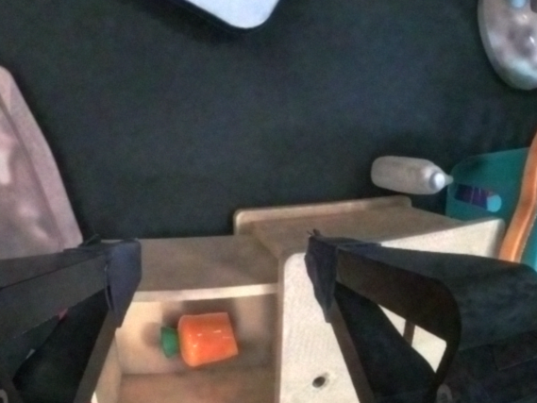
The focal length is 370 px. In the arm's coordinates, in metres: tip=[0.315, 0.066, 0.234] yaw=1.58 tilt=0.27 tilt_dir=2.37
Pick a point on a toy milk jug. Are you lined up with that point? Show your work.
Toy milk jug: at (413, 173)
Where the gripper would land: (188, 186)
Gap right in the image ≈ 0.144 m
Gap up in the image ≈ 0.011 m
Image right, in the arm's axes = (cos(yaw), sin(yaw)) = (cos(1.58), sin(1.58)) = (-0.009, 1.000)
Image up, in the arm's axes = (-sin(yaw), cos(yaw)) = (-1.000, -0.009)
Move = gap right * image right + gap up * image up = 0.144 * (-0.009, 1.000) + 0.011 * (-1.000, -0.009) = (-0.012, 0.144) m
New position = tip + move = (0.315, 0.066) + (-0.012, 0.144) = (0.303, 0.210) m
Distance to move = sqrt((-0.012)^2 + 0.144^2) = 0.144 m
Lined up (within 0.02 m)? 0.144 >= 0.02, so no
